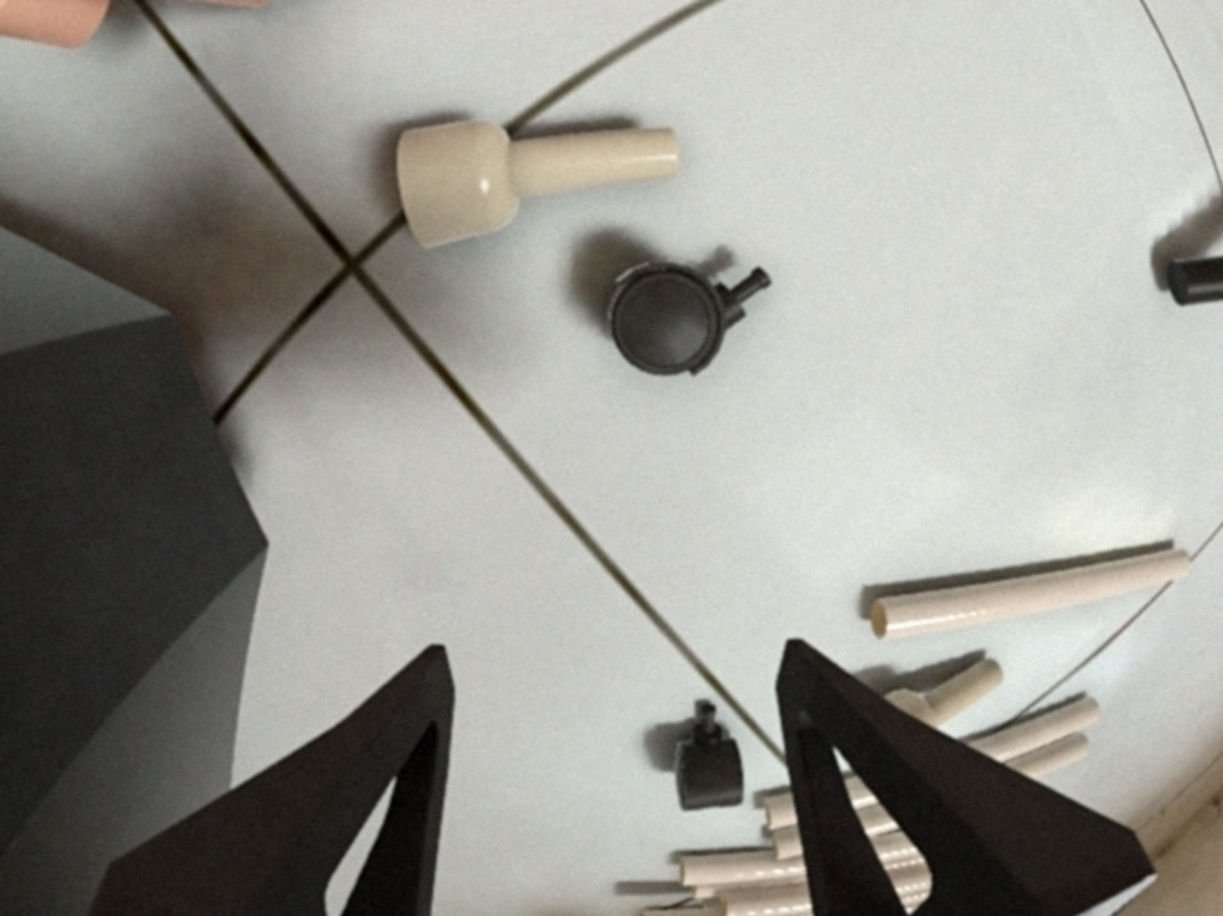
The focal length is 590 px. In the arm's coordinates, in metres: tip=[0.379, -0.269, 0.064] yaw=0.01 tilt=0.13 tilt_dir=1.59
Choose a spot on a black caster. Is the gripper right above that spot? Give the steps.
Black caster: pixel (699, 779)
Spot straight below the gripper: (605, 465)
Error right in the image ≈ 0.043 m
Error up in the image ≈ -0.143 m
Image right, in the arm's axes = (cos(yaw), sin(yaw)) = (cos(0.01), sin(0.01)) = (1.000, 0.010)
Image up, in the arm's axes = (-sin(yaw), cos(yaw)) = (-0.010, 1.000)
Move = error right · image right + error up · image up = 0.043 · (1.000, 0.010) + (-0.143) · (-0.010, 1.000) = (0.044, -0.143) m
Goal = tip + move = (0.379, -0.269) + (0.044, -0.143) = (0.423, -0.412) m
Length of the move = √(0.044² + (-0.143)²) = 0.150 m
Lined up (within 0.02 m)? 0.150 ≥ 0.02, so no
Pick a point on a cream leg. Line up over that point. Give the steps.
Cream leg: pixel (476, 193)
Spot straight below the gripper: (605, 465)
Error right in the image ≈ -0.038 m
Error up in the image ≈ 0.098 m
Image right, in the arm's axes = (cos(yaw), sin(yaw)) = (cos(0.01), sin(0.01)) = (1.000, 0.010)
Image up, in the arm's axes = (-sin(yaw), cos(yaw)) = (-0.010, 1.000)
Move = error right · image right + error up · image up = -0.038 · (1.000, 0.010) + 0.098 · (-0.010, 1.000) = (-0.039, 0.098) m
Goal = tip + move = (0.379, -0.269) + (-0.039, 0.098) = (0.340, -0.171) m
Length of the move = √((-0.039)² + 0.098²) = 0.105 m
Already lined up (within 0.02 m)? 0.105 ≥ 0.02, so no
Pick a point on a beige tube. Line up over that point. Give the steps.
Beige tube: pixel (1062, 717)
Spot straight below the gripper: (605, 465)
Error right in the image ≈ 0.291 m
Error up in the image ≈ -0.162 m
Image right, in the arm's axes = (cos(yaw), sin(yaw)) = (cos(0.01), sin(0.01)) = (1.000, 0.010)
Image up, in the arm's axes = (-sin(yaw), cos(yaw)) = (-0.010, 1.000)
Move = error right · image right + error up · image up = 0.291 · (1.000, 0.010) + (-0.162) · (-0.010, 1.000) = (0.293, -0.159) m
Goal = tip + move = (0.379, -0.269) + (0.293, -0.159) = (0.672, -0.428) m
Length of the move = √(0.293² + (-0.159)²) = 0.333 m
Already lined up (within 0.02 m)? 0.333 ≥ 0.02, so no
